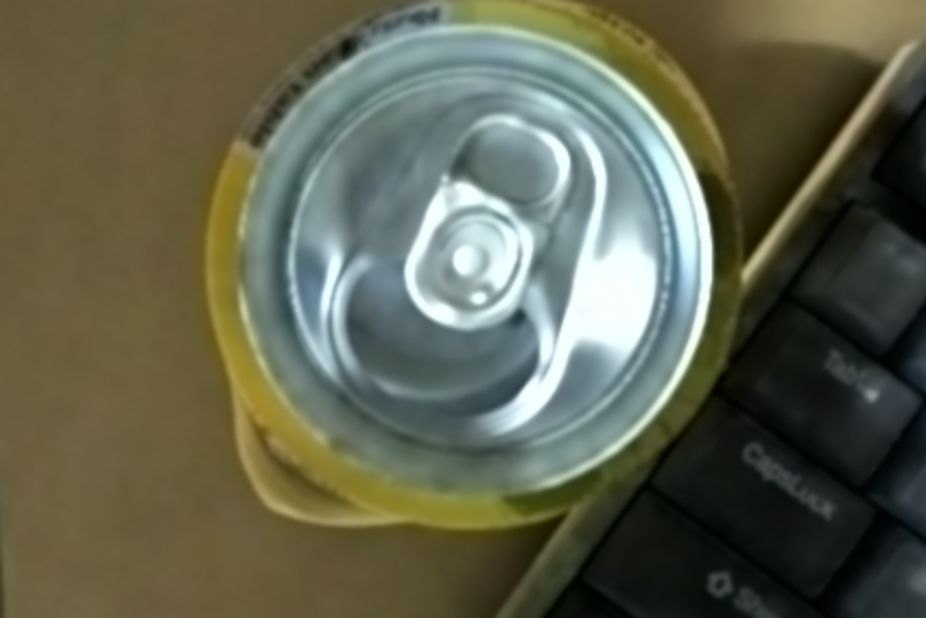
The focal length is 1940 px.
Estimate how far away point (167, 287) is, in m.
0.34
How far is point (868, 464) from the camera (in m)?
0.30
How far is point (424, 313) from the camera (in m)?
0.23
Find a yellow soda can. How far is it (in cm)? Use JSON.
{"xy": [523, 173], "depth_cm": 22.3}
